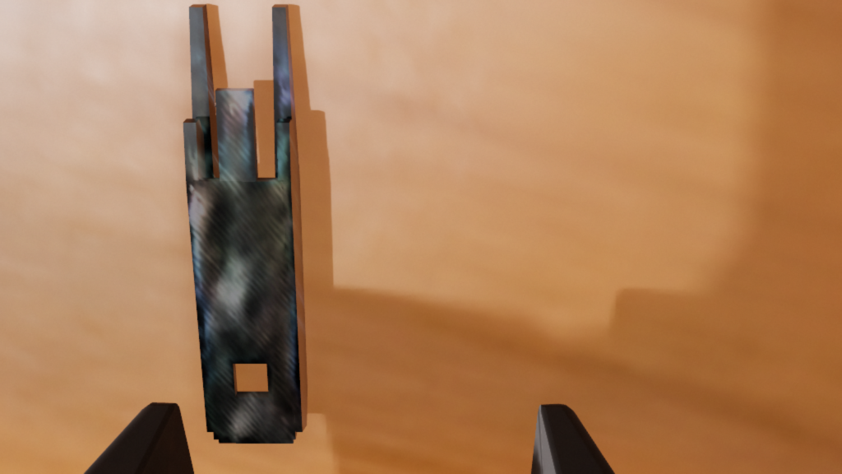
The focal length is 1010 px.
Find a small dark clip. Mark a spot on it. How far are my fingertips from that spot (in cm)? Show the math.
Where the fingertips would meet: pixel (361, 441), depth ≈ 10.8 cm
Small dark clip: pixel (236, 226), depth ≈ 12.6 cm
Forward = object depth - fingertip depth = 12.6 - 10.8 = 1.8 cm
Right of the fingertips ≈ -1.7 cm
Down from the fingertips ≈ -2.3 cm
Distance = sqrt(forward^2 + right^2 + down^2) = sqrt(1.8^2 + (-1.7)^2 + (-2.3)^2) = 3.4 cm
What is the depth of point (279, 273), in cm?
12.8
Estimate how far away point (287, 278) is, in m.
0.128
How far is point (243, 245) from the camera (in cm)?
12.7
